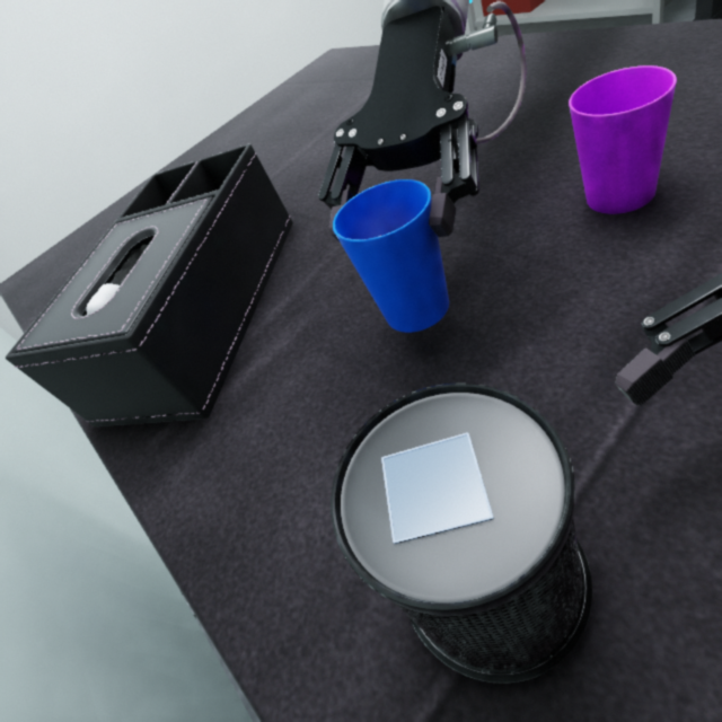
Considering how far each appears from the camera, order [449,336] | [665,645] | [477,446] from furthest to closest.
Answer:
1. [449,336]
2. [665,645]
3. [477,446]

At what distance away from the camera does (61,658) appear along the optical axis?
0.634 m

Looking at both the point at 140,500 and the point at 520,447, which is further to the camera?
the point at 140,500

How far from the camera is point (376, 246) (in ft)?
0.911

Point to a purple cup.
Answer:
(615, 166)

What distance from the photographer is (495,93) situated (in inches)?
23.01

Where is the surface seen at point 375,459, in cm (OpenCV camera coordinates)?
(0.5, 3.8, 19.4)

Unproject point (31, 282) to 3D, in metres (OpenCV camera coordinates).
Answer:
(-0.481, -0.114, 0.729)

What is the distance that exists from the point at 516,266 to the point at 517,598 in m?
0.276

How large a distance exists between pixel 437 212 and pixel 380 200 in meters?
0.053

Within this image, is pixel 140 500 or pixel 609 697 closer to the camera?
pixel 609 697

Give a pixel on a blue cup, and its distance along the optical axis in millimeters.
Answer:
(392, 214), 326 millimeters

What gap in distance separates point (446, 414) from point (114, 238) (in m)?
0.388

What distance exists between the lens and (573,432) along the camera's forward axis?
0.907 ft

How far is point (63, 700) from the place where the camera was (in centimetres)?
57.8

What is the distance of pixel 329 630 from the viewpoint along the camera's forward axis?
25.5 centimetres

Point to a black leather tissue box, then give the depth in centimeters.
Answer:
(201, 316), 39.7 centimeters

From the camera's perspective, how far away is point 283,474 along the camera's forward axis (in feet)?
1.084

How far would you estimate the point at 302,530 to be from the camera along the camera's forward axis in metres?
0.298

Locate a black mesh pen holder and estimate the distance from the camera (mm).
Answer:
[470, 478], 173 mm

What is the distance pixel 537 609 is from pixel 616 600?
73 millimetres
